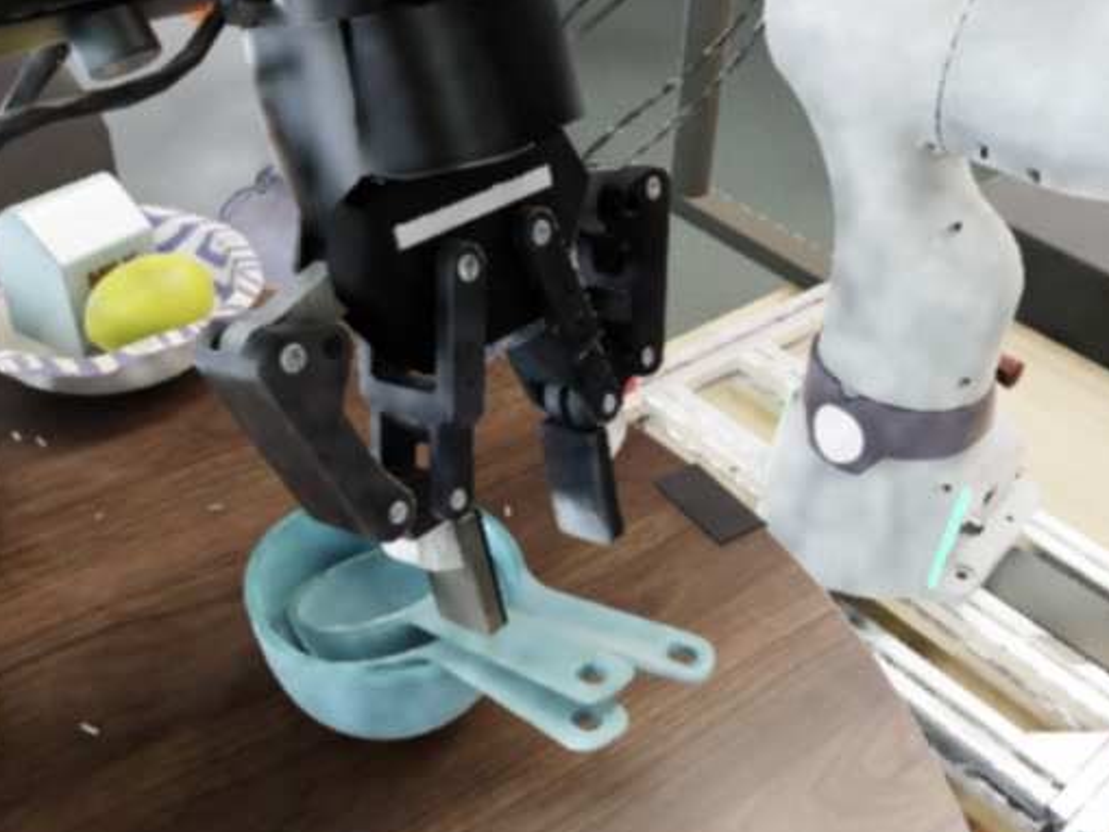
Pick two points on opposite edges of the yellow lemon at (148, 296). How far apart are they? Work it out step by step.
True size ≈ 5.7 cm
Edges: (85, 319), (211, 274)
Size in pixels = √((211 - 85)² + (319 - 274)²) = 134 px
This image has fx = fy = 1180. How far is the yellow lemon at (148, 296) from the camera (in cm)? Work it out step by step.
Depth = focal length × true size / size in pixels = 1180 × 5.7 / 134 = 50.2 cm
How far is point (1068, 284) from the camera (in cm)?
111.8
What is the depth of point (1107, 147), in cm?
55.5
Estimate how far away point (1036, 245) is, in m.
1.126
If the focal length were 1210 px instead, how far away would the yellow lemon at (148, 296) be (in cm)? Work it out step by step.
Depth = focal length × true size / size in pixels = 1210 × 5.7 / 134 = 51.5 cm
